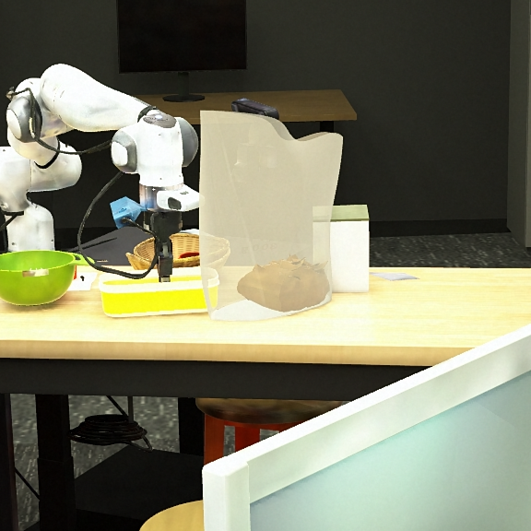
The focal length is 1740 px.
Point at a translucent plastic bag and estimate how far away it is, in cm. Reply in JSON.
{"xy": [259, 264], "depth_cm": 341.1}
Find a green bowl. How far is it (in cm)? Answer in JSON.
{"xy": [11, 277], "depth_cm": 353.2}
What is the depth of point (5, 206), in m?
4.124
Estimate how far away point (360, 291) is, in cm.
360.4
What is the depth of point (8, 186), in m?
4.092
